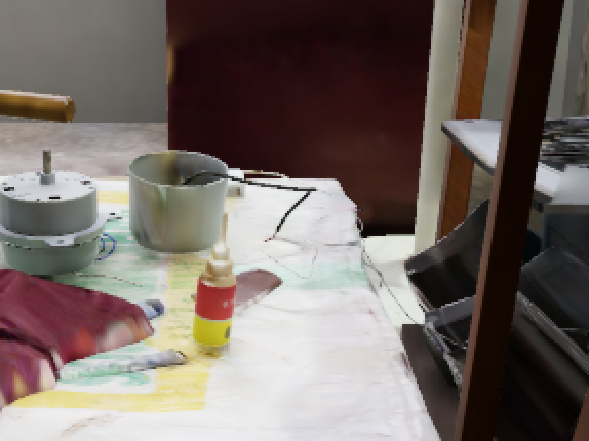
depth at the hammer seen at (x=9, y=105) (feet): 4.5
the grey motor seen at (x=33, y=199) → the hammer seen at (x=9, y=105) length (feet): 0.3
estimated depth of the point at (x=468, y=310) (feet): 5.0
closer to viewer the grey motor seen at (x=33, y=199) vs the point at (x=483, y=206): grey motor seen at (x=33, y=199)
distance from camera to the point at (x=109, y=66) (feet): 9.9
